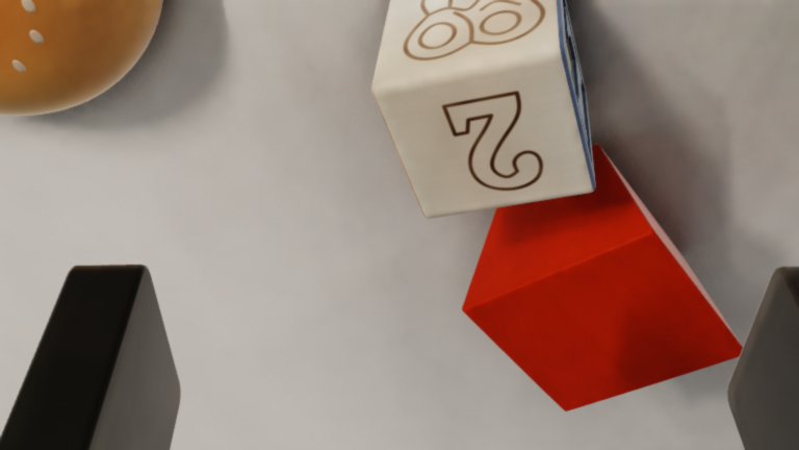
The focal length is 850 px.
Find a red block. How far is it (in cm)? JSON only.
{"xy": [597, 336], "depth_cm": 16.7}
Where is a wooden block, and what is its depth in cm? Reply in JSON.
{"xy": [498, 108], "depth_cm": 13.4}
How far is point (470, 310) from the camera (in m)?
0.166
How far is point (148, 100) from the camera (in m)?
0.179
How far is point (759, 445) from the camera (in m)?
0.087
